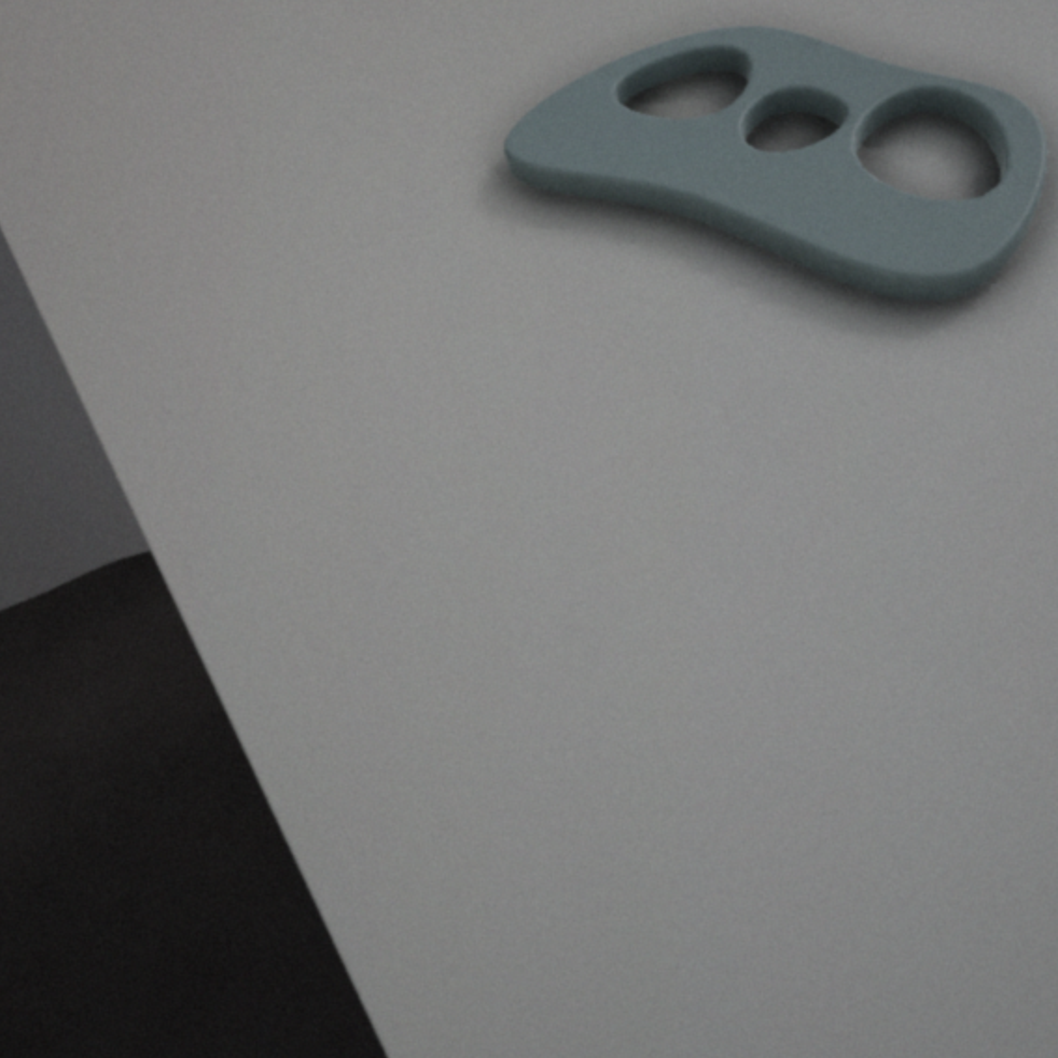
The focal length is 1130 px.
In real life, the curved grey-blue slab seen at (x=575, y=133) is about 0.103 m long.
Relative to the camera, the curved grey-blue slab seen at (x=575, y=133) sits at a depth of 0.244 m.
